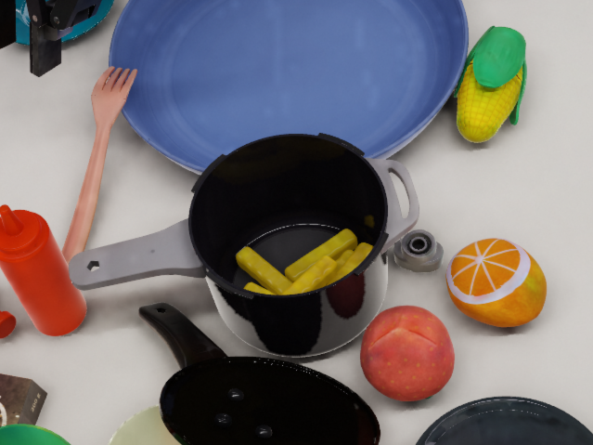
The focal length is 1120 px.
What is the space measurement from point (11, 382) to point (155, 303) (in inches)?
3.88

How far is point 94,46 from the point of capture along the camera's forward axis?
33.25 inches

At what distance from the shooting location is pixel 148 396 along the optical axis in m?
0.671

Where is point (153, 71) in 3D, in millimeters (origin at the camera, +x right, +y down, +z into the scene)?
(-103, -109, 809)

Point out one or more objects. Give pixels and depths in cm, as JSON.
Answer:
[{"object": "toy corn", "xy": [486, 81], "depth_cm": 72.8}, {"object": "red fruit", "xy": [406, 346], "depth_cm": 61.5}, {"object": "red ketchup bottle", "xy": [57, 298], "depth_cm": 66.9}, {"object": "black pan", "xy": [265, 398], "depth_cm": 63.7}, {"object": "black pot", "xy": [300, 192], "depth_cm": 71.0}, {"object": "pink fork", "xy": [106, 117], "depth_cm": 75.2}]

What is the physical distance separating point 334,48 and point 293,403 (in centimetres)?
28.3

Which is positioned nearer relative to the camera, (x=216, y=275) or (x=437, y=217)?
(x=216, y=275)

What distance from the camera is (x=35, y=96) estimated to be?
822mm

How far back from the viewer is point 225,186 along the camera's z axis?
67.8cm

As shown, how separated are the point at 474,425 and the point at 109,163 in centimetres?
32.2

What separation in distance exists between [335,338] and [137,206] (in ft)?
0.593

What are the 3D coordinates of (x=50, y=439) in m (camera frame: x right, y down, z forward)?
(-0.127, 0.112, 0.579)

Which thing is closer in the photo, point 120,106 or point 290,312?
point 290,312

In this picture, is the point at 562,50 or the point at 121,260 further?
the point at 562,50

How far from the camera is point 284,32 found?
81.8 centimetres

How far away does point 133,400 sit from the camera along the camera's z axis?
0.671m

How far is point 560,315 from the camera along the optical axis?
0.674m

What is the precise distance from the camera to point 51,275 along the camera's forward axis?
0.653 metres
